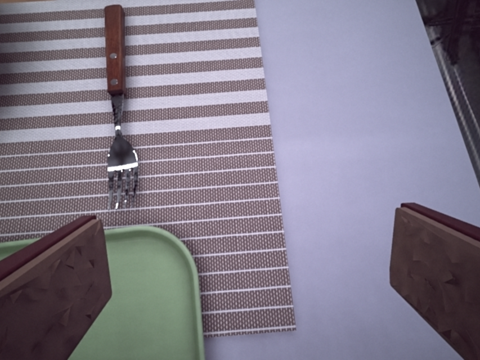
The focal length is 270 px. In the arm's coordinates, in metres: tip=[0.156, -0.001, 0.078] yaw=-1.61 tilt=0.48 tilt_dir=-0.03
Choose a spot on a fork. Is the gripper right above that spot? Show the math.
Fork: at (113, 28)
Going straight down, the gripper lands at: (241, 257)
Offset right in the image ≈ -0.107 m
Offset up in the image ≈ 0.202 m
Image right, in the arm's axes = (cos(yaw), sin(yaw)) = (cos(-1.61), sin(-1.61)) = (-0.039, -0.999)
Image up, in the arm's axes = (-sin(yaw), cos(yaw)) = (0.999, -0.039)
Move = offset right · image right + offset up · image up = -0.107 · (-0.039, -0.999) + 0.202 · (0.999, -0.039) = (0.206, 0.099) m
Target = tip + move = (0.156, -0.001) + (0.206, 0.099) = (0.362, 0.098) m
Distance to move = √(0.206² + 0.099²) = 0.229 m
Lined up (within 0.02 m)? 0.229 ≥ 0.02, so no
